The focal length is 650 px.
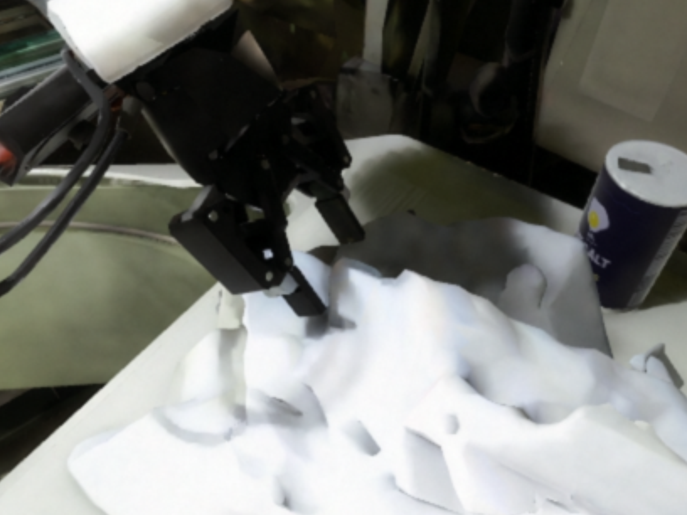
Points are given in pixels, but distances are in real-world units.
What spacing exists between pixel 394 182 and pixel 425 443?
0.392 meters

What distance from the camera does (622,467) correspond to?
0.315 m

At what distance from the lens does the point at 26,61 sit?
3.458ft

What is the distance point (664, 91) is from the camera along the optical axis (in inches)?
65.49

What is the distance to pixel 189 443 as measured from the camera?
414mm

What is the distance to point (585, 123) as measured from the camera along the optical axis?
6.096ft

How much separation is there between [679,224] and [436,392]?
0.294 meters

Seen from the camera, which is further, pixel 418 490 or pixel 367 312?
pixel 367 312

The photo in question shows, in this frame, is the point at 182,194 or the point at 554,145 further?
the point at 554,145

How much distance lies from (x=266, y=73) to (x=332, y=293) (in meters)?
0.139

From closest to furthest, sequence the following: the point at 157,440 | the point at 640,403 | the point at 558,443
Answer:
the point at 558,443
the point at 640,403
the point at 157,440

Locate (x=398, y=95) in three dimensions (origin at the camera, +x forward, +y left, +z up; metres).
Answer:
(2.041, -0.176, 0.509)

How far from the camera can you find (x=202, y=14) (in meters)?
0.270

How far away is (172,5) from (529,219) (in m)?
0.491

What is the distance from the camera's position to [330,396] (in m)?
0.387

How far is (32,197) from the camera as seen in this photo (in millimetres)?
739

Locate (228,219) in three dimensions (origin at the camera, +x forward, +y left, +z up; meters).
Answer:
(0.345, 0.059, 0.020)
